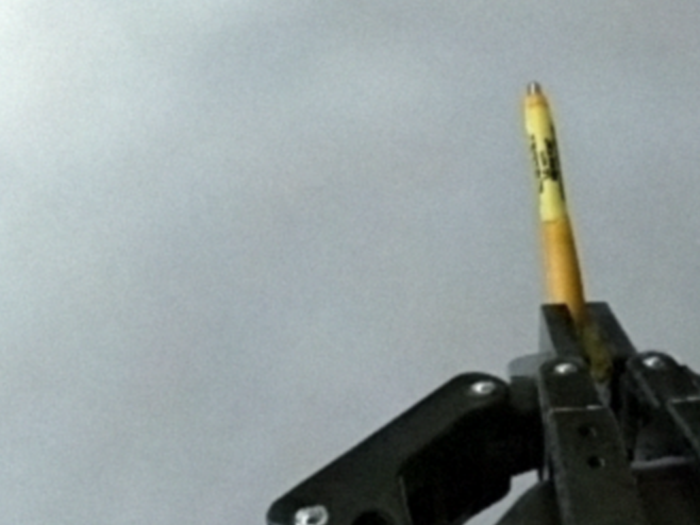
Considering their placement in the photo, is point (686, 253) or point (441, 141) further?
point (441, 141)

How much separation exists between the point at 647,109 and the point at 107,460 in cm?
32.7

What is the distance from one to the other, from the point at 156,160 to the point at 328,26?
13.8 centimetres

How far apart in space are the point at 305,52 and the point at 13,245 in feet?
0.68

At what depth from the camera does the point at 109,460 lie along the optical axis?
0.789ft

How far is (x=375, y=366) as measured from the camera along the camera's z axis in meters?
0.24

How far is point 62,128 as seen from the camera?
35.6cm

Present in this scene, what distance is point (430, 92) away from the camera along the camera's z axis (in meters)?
0.32

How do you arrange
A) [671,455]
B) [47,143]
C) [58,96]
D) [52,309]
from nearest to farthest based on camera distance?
[671,455] < [52,309] < [47,143] < [58,96]

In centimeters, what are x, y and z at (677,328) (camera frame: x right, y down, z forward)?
(14.1, 2.9, 23.0)

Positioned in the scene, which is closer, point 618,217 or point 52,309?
point 618,217

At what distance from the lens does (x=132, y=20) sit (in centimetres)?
40.8

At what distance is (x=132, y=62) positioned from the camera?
0.38m

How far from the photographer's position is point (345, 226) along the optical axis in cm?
28.2

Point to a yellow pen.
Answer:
(552,202)

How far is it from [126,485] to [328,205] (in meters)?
0.16

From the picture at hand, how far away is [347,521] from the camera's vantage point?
0.08 meters

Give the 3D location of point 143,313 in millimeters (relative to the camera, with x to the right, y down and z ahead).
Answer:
(-100, 23, 275)
